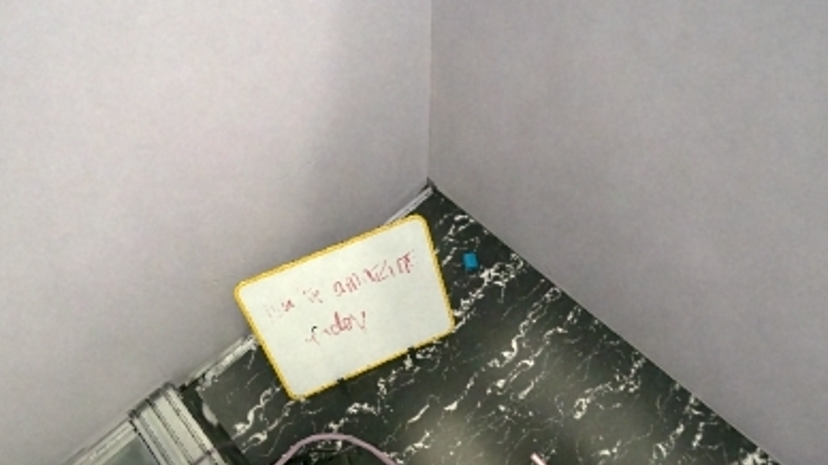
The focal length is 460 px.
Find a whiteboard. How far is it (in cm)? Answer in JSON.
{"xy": [397, 278], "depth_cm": 86.4}
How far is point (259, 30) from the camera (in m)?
0.569
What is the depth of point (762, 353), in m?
0.701
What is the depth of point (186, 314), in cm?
83.9
